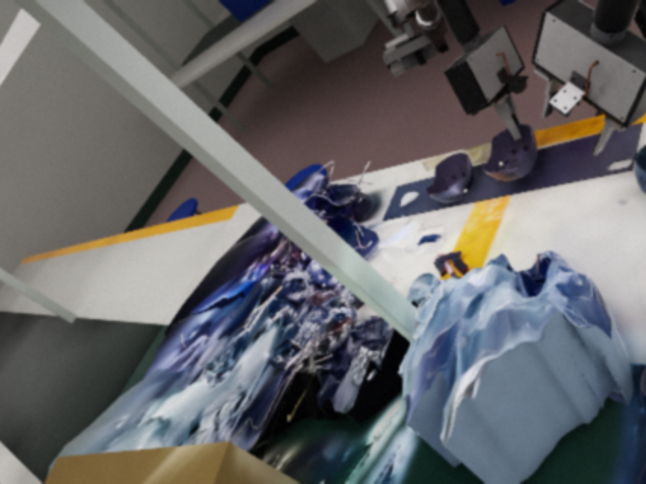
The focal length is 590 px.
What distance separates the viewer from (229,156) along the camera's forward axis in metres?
0.681

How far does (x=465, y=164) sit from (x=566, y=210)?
0.904 ft

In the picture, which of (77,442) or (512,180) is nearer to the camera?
(512,180)

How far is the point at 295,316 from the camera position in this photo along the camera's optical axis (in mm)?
1149

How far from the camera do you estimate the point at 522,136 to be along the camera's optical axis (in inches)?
40.71

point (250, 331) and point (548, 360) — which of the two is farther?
point (250, 331)

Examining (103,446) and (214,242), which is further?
(214,242)

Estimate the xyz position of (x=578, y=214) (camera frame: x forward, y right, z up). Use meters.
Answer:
(0.896, 0.388, 0.042)

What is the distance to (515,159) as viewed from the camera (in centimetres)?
102.6

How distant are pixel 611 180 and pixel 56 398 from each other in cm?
186.3

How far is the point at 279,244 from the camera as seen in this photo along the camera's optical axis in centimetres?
125.0

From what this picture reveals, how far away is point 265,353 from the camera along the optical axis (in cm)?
115.3

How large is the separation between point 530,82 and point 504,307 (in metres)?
2.176

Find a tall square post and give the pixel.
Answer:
(186,114)

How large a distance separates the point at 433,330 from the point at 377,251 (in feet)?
1.423

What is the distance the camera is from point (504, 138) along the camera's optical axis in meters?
1.052

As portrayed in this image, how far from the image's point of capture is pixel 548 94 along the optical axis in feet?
2.633

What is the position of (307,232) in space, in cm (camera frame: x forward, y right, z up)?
(74.2, -1.9, 1.2)
